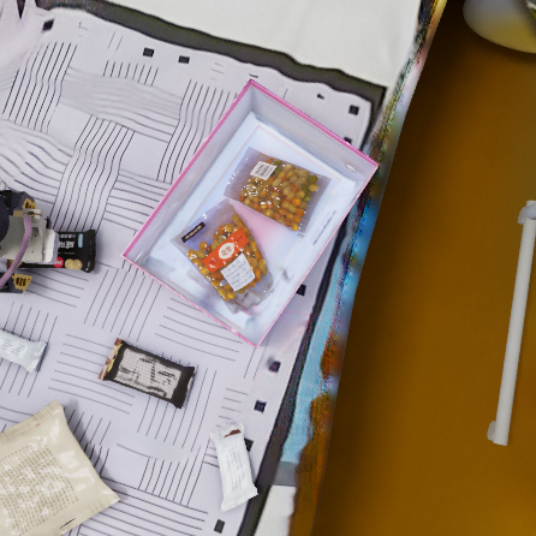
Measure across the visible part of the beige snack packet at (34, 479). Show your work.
Actual size ≈ 15.4 cm
Endpoints: (4, 431), (66, 532)
Size in the image = √((66 − 4)² + (532 − 431)²) = 119 px
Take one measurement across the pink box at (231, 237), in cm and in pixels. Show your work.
Actual size ≈ 30.3 cm
Endpoints: (188, 302), (313, 119)
Size in the image = √((313 − 188)² + (302 − 119)²) = 222 px
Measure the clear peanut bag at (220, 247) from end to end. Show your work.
Actual size ≈ 14.7 cm
Endpoints: (198, 218), (262, 301)
Size in the image = √((262 − 198)² + (301 − 218)²) = 105 px
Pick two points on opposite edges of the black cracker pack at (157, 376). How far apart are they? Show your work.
Actual size ≈ 12.0 cm
Endpoints: (107, 357), (188, 389)
Size in the image = √((188 − 107)² + (389 − 357)²) = 87 px
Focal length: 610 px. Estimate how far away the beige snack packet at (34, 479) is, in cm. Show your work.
Depth = focal length × actual size / size in the image = 610 × 15.4 / 119 = 78.9 cm
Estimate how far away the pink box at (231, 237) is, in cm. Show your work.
Depth = focal length × actual size / size in the image = 610 × 30.3 / 222 = 83.3 cm
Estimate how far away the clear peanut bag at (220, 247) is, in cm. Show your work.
Depth = focal length × actual size / size in the image = 610 × 14.7 / 105 = 85.4 cm
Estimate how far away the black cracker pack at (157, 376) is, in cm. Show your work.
Depth = focal length × actual size / size in the image = 610 × 12.0 / 87 = 84.1 cm
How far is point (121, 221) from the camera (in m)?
0.864
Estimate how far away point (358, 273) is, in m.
0.891
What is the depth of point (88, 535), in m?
0.799
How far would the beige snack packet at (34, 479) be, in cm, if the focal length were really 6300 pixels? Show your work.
Depth = focal length × actual size / size in the image = 6300 × 15.4 / 119 = 815.3 cm
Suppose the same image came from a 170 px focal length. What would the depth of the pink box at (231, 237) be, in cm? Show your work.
Depth = focal length × actual size / size in the image = 170 × 30.3 / 222 = 23.2 cm
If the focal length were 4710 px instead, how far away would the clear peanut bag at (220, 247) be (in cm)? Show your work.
Depth = focal length × actual size / size in the image = 4710 × 14.7 / 105 = 659.4 cm
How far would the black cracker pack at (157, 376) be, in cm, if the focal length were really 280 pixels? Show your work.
Depth = focal length × actual size / size in the image = 280 × 12.0 / 87 = 38.6 cm
